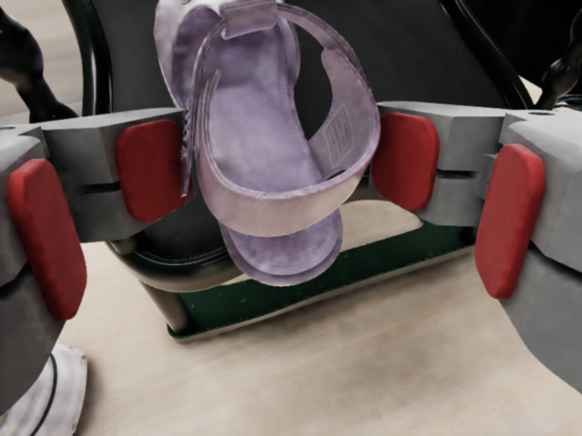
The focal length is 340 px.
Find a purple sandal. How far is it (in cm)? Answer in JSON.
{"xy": [249, 158], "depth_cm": 15.1}
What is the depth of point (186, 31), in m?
0.180
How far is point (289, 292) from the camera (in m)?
0.269
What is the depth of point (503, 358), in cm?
23.2
